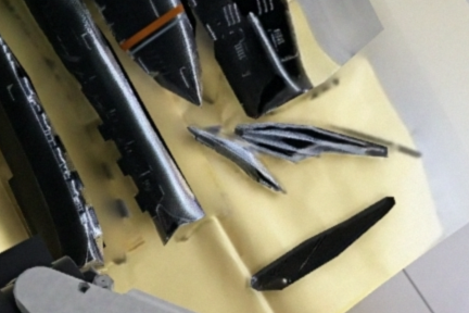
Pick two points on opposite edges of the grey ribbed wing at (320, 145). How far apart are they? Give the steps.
True span ≈ 14.8 cm
Edges: (242, 138), (387, 151)
Apparent span = √((387 − 242)² + (151 − 138)²) = 146 px
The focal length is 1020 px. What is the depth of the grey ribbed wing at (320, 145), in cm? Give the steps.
Depth = focal length × true span / apparent span = 1020 × 14.8 / 146 = 103.4 cm
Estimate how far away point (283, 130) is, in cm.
97.3
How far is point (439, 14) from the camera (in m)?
1.065
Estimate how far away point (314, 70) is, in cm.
95.7
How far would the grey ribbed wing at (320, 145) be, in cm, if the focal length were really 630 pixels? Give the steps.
Depth = focal length × true span / apparent span = 630 × 14.8 / 146 = 63.9 cm
